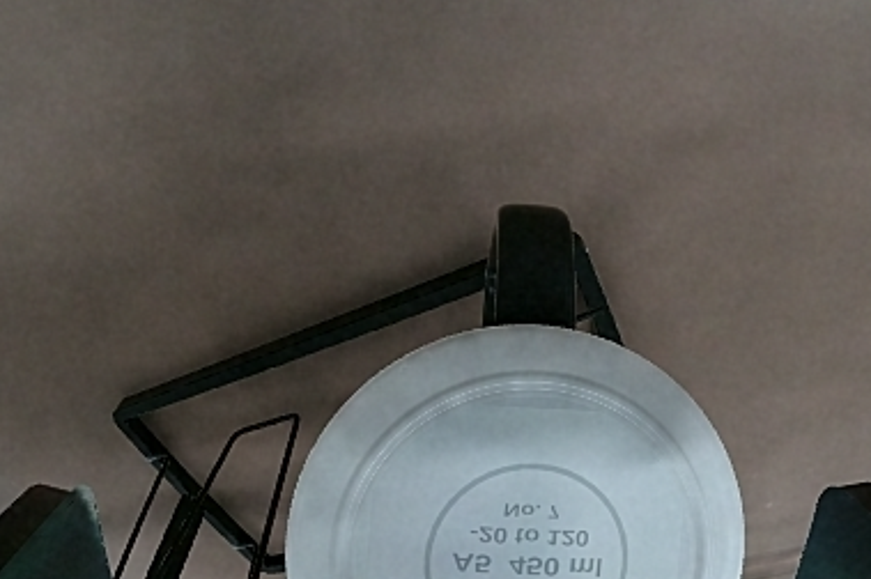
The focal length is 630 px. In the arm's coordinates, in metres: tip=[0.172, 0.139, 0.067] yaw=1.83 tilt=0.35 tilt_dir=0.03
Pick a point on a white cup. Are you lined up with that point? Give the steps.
White cup: pixel (543, 536)
Where the gripper would land: (477, 335)
Gap right in the picture ≈ 0.013 m
Gap up in the picture ≈ -0.023 m
Picture right, in the arm's axes = (cos(yaw), sin(yaw)) = (cos(1.83), sin(1.83)) = (-0.256, 0.967)
Picture up, in the arm's axes = (-sin(yaw), cos(yaw)) = (-0.967, -0.256)
Move = gap right × picture right + gap up × picture up = 0.013 × (-0.256, 0.967) + (-0.023) × (-0.967, -0.256) = (0.019, 0.018) m
New position = tip + move = (0.172, 0.139) + (0.019, 0.018) = (0.191, 0.157) m
Distance to move = √(0.019² + 0.018²) = 0.026 m
Lined up (within 0.02 m)? 0.026 ≥ 0.02, so no
